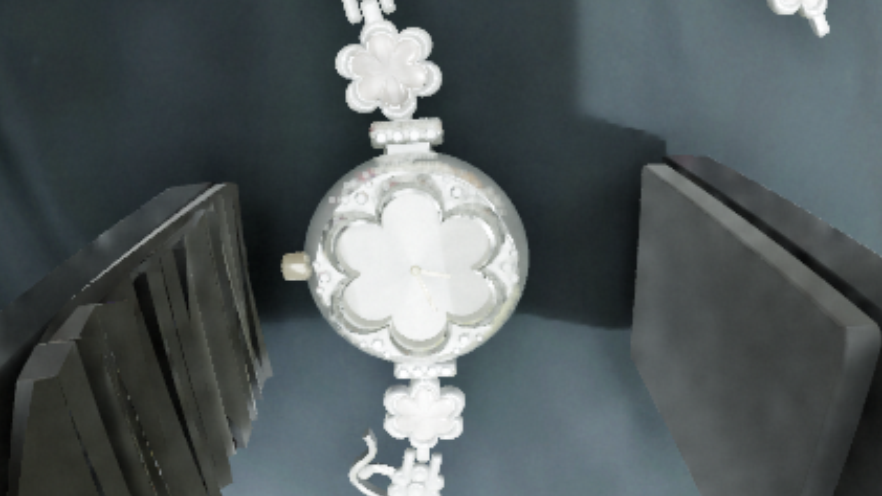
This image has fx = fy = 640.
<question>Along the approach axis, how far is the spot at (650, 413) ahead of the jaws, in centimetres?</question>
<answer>approximately 0.8 centimetres</answer>
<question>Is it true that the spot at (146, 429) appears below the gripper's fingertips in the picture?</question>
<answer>yes</answer>
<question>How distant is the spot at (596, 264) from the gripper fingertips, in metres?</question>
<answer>approximately 0.023 metres</answer>
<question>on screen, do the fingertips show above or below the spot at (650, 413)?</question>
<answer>above</answer>
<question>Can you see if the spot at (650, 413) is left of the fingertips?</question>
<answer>no</answer>
